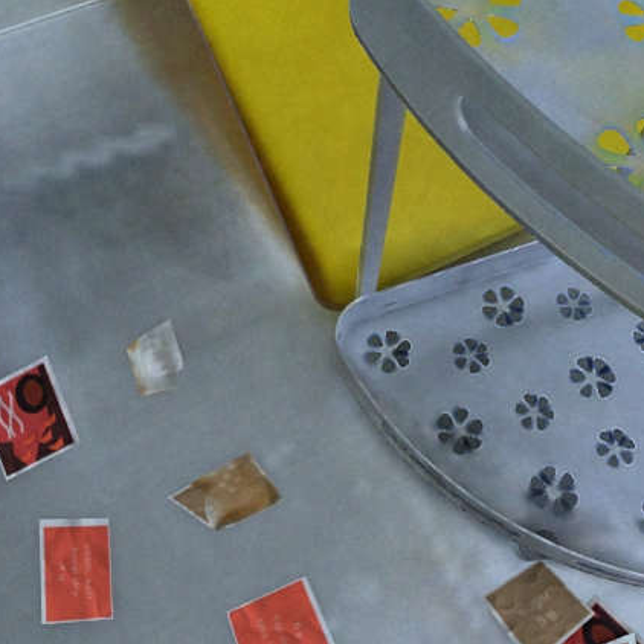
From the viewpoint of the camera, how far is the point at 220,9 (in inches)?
18.87

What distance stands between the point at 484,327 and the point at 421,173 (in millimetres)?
113

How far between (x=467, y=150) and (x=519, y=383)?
293mm

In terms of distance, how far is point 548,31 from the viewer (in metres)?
0.189

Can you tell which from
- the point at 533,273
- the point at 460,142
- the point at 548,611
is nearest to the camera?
the point at 460,142

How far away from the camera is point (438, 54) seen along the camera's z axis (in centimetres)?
15.6

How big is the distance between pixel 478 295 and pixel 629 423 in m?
0.118

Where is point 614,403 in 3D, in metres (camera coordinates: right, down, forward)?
(0.176, 0.049, 0.433)

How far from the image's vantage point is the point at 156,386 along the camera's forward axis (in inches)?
18.43

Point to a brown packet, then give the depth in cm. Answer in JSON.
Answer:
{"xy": [544, 608], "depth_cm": 41.7}

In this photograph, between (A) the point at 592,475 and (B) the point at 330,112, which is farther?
(B) the point at 330,112

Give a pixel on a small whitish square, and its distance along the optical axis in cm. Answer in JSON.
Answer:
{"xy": [148, 367], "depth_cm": 47.2}

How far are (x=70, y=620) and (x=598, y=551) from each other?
0.977ft

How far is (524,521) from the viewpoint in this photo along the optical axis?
0.407 meters

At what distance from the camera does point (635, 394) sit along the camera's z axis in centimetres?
43.5

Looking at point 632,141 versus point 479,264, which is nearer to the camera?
point 632,141

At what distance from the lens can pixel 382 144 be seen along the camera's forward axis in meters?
0.290

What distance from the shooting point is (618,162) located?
0.570 ft

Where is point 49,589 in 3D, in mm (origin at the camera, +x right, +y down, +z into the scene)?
(-155, 152, 425)
